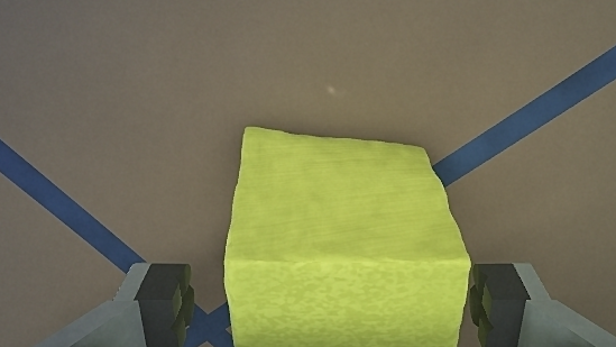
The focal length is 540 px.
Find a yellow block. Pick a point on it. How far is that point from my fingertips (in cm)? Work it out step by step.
Where the fingertips would meet: at (331, 279), depth ≈ 15.2 cm
Yellow block: at (305, 295), depth ≈ 12.0 cm
Forward = object depth − fingertip depth = 12.0 − 15.2 = -3.2 cm
Right of the fingertips ≈ -0.6 cm
Down from the fingertips ≈ -0.5 cm
Straight-line distance = √(forward² + right² + down²) = √((-3.2)² + (-0.6)² + (-0.5)²) = 3.3 cm
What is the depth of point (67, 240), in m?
0.19
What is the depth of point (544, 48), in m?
0.16
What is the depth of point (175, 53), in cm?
16.0
